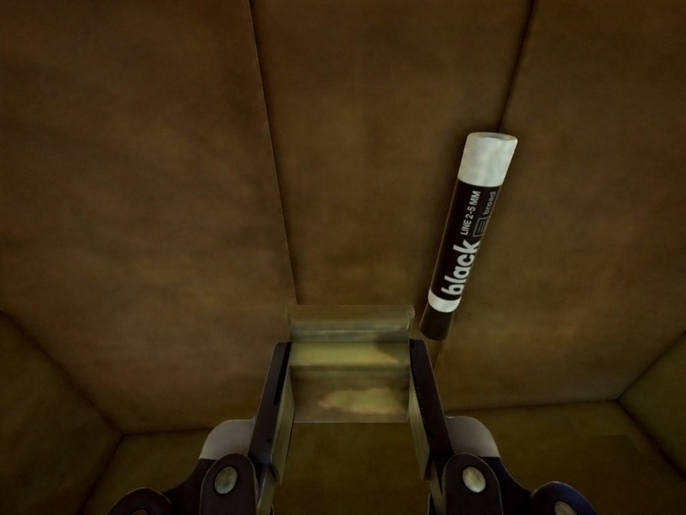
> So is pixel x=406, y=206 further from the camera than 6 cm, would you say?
Yes.
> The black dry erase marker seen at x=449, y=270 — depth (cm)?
14.0
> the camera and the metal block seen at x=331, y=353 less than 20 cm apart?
Yes.
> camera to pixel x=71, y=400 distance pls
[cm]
20.2
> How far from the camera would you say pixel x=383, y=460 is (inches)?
8.7
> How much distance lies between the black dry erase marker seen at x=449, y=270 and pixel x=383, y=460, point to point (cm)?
17.7
